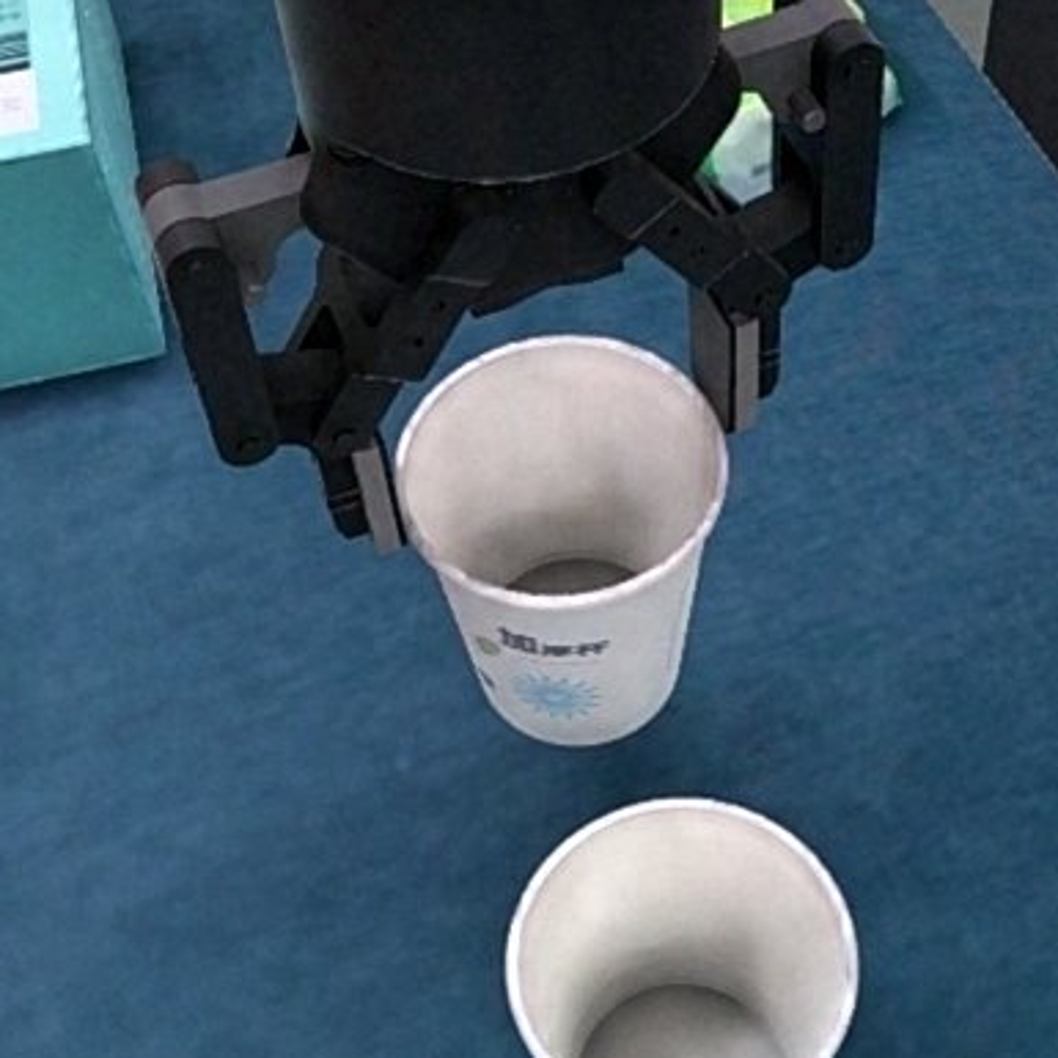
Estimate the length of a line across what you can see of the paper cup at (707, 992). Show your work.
True span ≈ 7.1 cm
Opposite edges: (509, 992), (856, 992)
Apparent span = 856 - 509 = 347 px
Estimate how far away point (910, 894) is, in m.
0.502
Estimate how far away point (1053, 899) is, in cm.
49.9
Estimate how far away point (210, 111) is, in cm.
70.4
